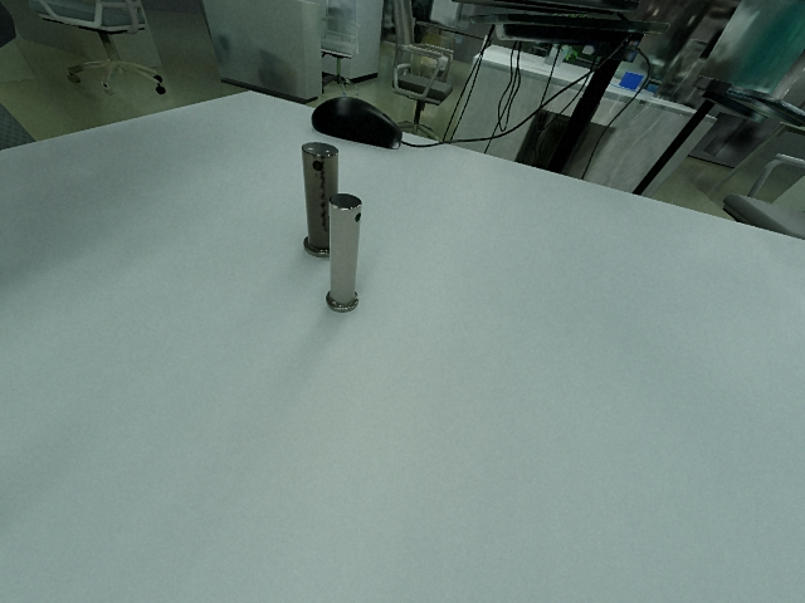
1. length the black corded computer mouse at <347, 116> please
11 centimeters
